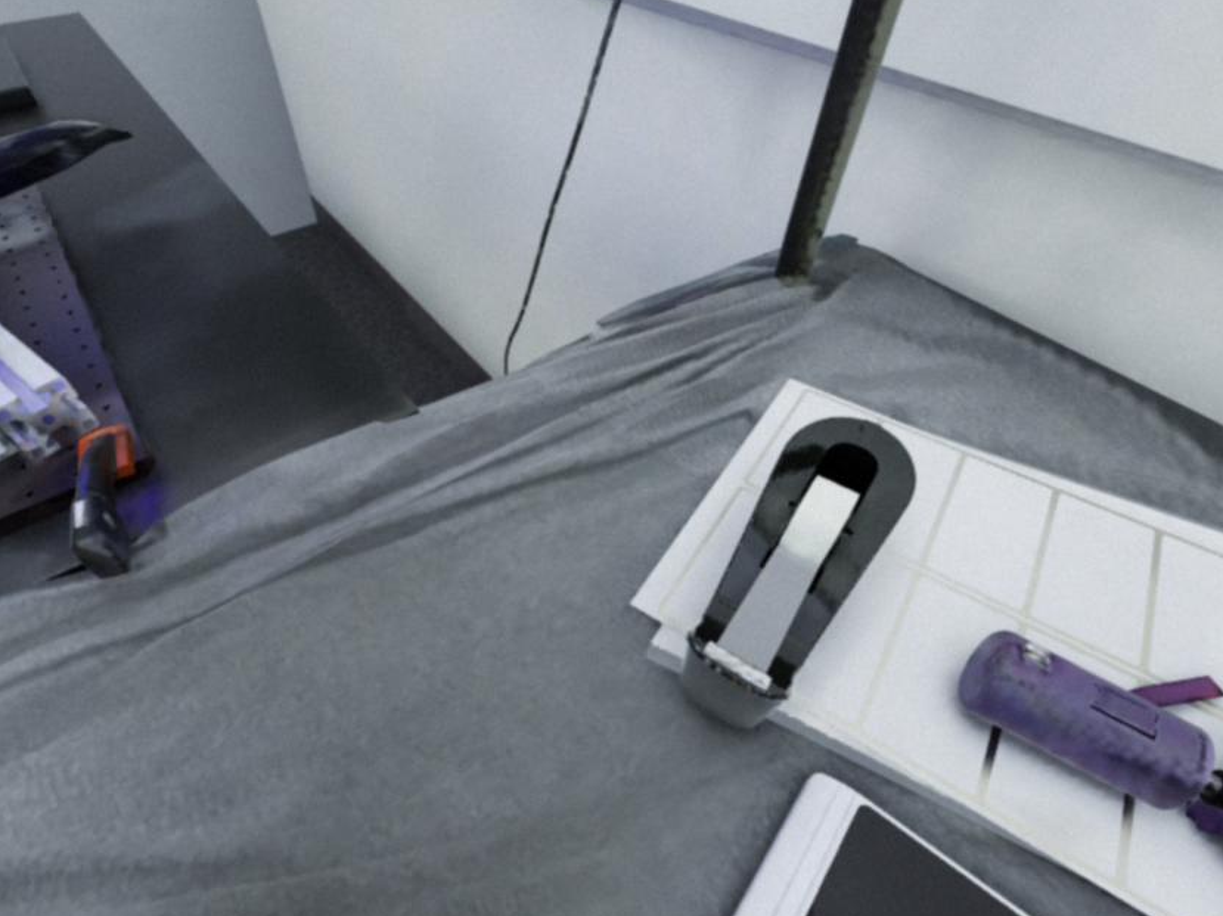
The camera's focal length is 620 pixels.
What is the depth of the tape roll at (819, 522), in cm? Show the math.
Actual size: about 3.7 cm
Edges: (800, 557), (837, 484)
Size in pixels = sqrt((837 - 800)^2 + (557 - 484)^2) = 82 px
Distance from the camera = focal length * actual size / size in pixels = 620 * 3.7 / 82 = 28.0 cm
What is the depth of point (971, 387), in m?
0.427
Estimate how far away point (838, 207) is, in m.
0.551
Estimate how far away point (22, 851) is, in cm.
24.9
